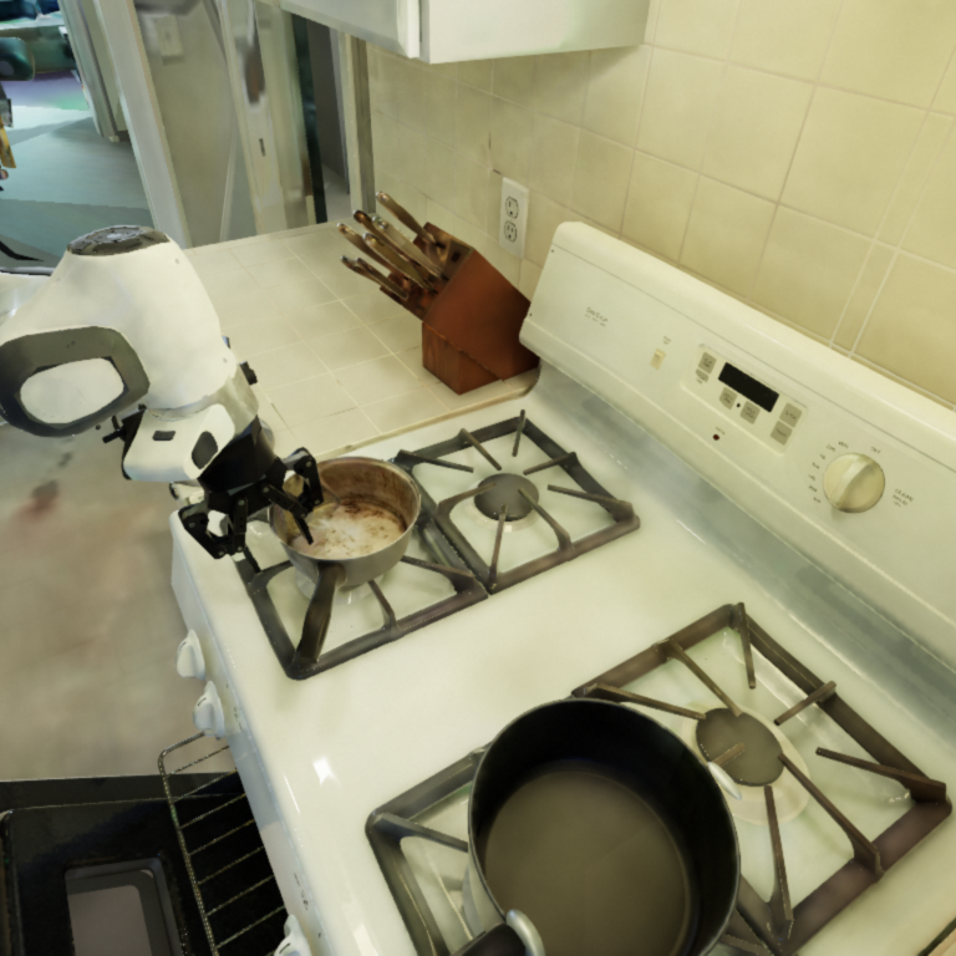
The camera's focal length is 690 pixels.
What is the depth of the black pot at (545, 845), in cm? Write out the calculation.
Actual span ≈ 19.1 cm
Edge pixels: (468, 826), (735, 830)
Span in pixels = √((735 − 468)² + (830 − 826)²) = 267 px
Distance = focal length × actual span ÷ span in pixels = 690 × 19.1 ÷ 267 = 49.4 cm
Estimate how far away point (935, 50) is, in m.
0.564
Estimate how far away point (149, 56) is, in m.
2.035
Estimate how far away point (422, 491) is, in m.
0.896
